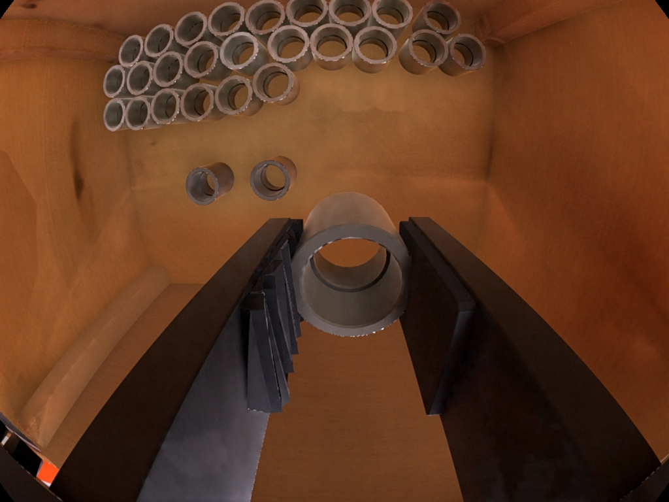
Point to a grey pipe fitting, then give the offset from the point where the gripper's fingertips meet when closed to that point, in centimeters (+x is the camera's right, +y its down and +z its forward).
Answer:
(328,298), offset (-0.6, 1.0, -0.1)

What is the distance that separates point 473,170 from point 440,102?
71 mm

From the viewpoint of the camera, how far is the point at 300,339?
0.705 feet

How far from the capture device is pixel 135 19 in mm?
139

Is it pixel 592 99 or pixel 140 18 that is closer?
pixel 592 99

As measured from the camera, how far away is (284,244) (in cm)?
6.2

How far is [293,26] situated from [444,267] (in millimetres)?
208

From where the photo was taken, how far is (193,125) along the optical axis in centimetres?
22.2

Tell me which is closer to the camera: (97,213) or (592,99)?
(592,99)

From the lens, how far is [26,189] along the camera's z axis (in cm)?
11.4

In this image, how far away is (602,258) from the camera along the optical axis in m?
0.10

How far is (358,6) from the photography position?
0.16m

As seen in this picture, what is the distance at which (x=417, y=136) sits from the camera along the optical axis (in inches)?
8.79

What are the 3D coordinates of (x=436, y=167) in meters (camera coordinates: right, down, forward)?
(0.091, -0.075, 0.233)

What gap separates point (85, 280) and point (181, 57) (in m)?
0.21

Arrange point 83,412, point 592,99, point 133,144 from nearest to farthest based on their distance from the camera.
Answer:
point 592,99 → point 83,412 → point 133,144

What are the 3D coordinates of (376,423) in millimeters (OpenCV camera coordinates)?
(25, 104, 146)

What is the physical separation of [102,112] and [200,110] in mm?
110
